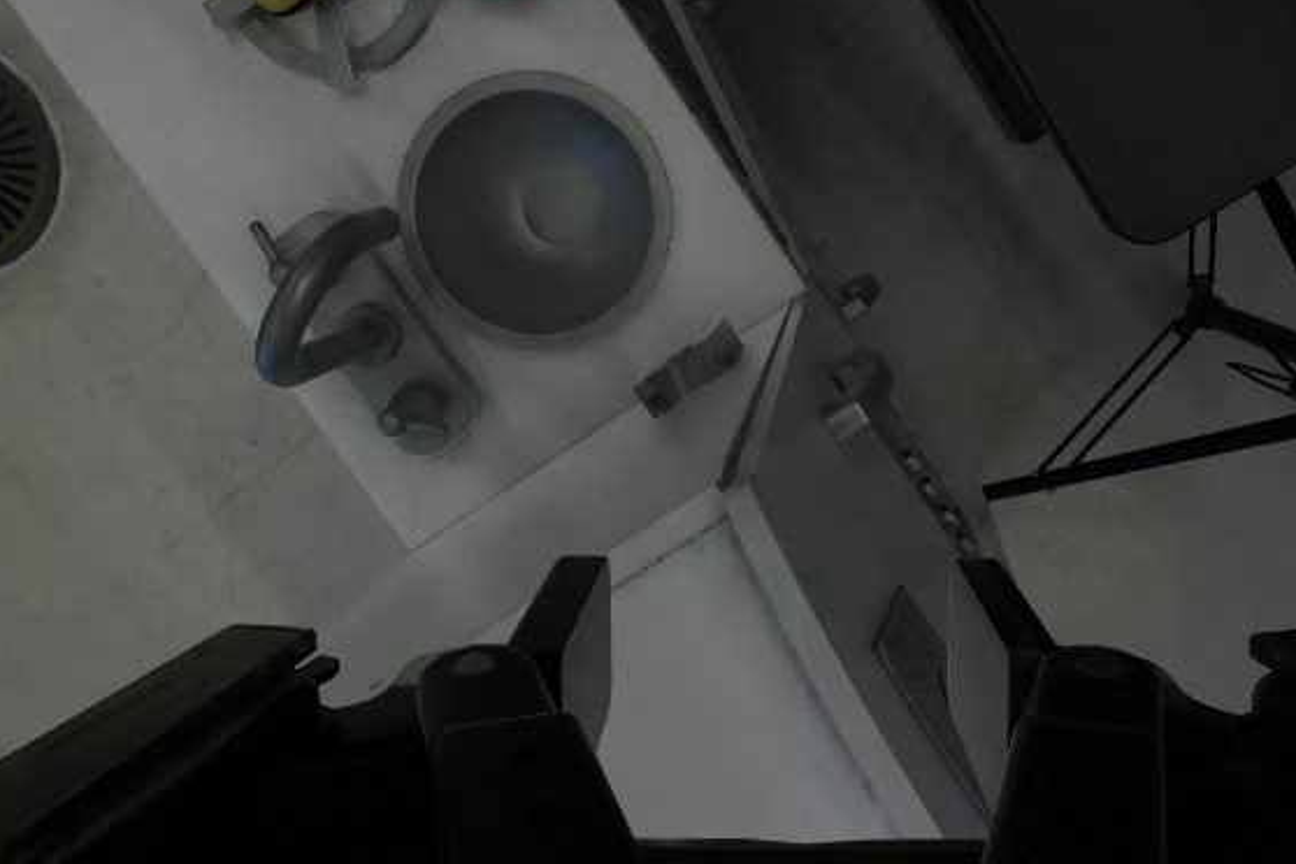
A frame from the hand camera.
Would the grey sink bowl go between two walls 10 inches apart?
yep

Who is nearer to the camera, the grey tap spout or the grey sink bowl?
the grey tap spout

